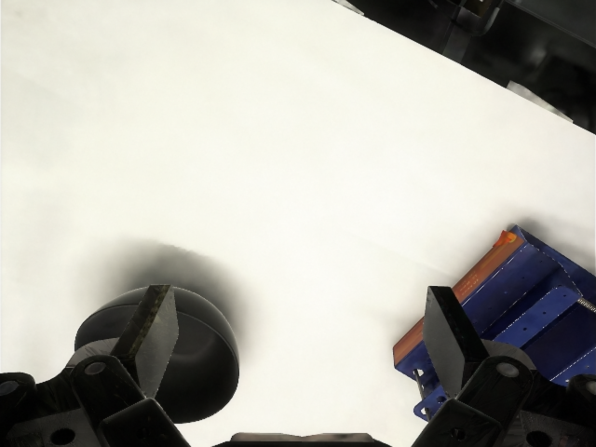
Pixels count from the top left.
depth from camera for the spot at x=346, y=444
In millimeters, please. -> 95 millimetres
So how far is the spot at x=536, y=354 from the spot at x=498, y=158 in millimeters? -> 192 millimetres
What's the depth of the spot at x=197, y=155 in this frame in millimeters? -> 436 millimetres
Is the spot at x=536, y=354 more in the foreground than the spot at x=3, y=40? (Y/N) -> N
Let me know the depth of the spot at x=140, y=53. In millimeters, please. -> 398 millimetres
How far away does the spot at x=498, y=158 sit from the point where this was shot in millimeters? -> 395 millimetres
